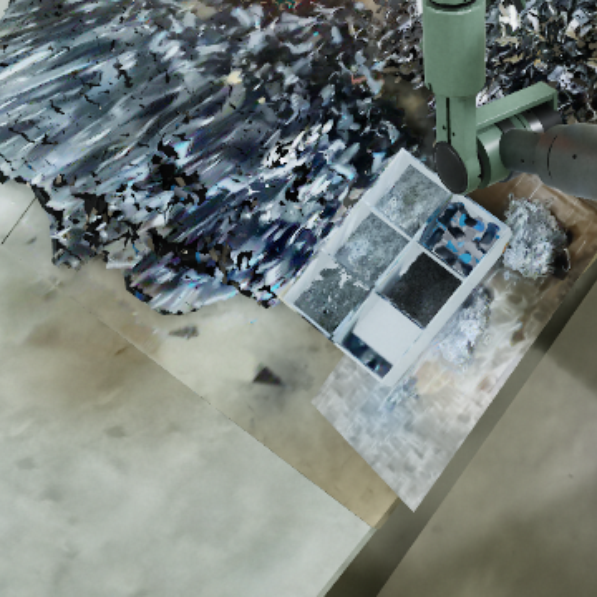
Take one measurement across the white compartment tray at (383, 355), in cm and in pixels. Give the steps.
True span ≈ 18.1 cm
Edge pixels: (345, 222), (454, 312)
Span in the image = √((454 - 345)² + (312 - 222)²) = 141 px
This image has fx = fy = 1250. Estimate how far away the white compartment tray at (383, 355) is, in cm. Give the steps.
Distance from the camera = focal length · true span / span in the image = 1250 · 18.1 / 141 = 160.5 cm
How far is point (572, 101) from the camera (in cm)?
153.9
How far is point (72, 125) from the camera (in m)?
1.64
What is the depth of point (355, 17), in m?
1.62
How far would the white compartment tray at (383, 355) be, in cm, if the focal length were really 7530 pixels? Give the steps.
Distance from the camera = focal length · true span / span in the image = 7530 · 18.1 / 141 = 966.6 cm
